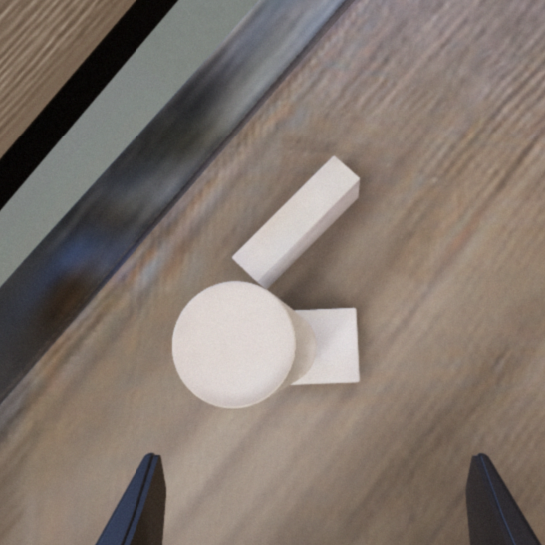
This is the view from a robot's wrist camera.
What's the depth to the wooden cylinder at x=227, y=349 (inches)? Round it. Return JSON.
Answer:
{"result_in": 5}
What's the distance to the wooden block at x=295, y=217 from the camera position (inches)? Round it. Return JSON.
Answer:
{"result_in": 9}
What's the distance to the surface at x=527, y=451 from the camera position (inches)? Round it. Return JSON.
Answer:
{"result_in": 9}
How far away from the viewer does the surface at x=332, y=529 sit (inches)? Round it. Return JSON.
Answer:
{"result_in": 9}
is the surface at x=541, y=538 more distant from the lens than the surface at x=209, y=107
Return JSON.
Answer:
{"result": false}
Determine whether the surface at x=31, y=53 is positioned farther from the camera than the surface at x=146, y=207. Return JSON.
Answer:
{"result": false}
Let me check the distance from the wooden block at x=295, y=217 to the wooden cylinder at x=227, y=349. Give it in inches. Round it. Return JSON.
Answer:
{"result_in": 4}
